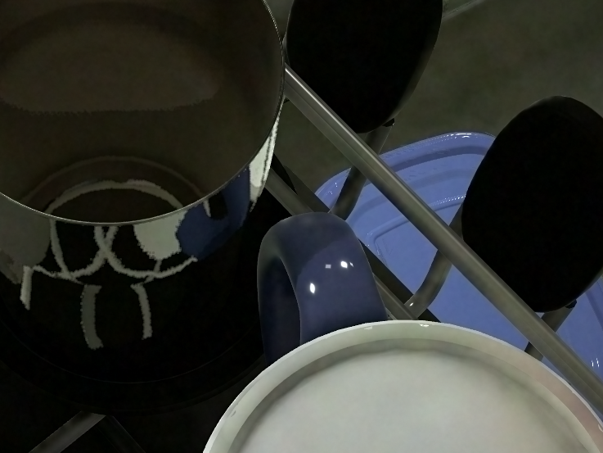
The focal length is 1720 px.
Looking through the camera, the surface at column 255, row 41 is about 35.2 cm away.
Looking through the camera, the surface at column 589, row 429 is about 31.2 cm away.
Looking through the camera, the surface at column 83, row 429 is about 40.5 cm away.
